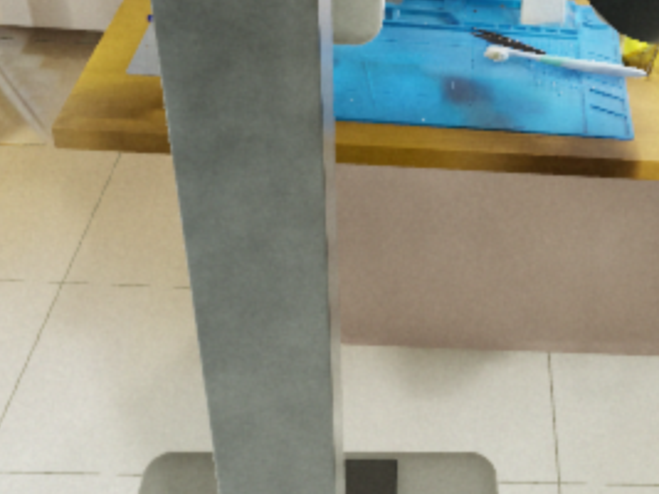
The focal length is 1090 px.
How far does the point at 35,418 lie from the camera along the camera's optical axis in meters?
1.859

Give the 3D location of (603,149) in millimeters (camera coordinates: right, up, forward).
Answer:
(288, 104, 1125)

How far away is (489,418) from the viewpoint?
1.808 m

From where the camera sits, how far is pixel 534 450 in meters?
1.748

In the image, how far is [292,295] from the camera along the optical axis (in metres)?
0.848

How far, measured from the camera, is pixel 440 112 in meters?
1.181

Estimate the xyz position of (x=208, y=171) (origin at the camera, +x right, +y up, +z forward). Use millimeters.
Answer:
(-79, 52, 783)

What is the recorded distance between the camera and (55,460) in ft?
5.869

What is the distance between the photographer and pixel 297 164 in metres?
0.773

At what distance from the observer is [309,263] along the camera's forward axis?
82.7 cm

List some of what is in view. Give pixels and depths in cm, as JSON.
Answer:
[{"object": "white bottle", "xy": [541, 1], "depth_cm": 130.9}]
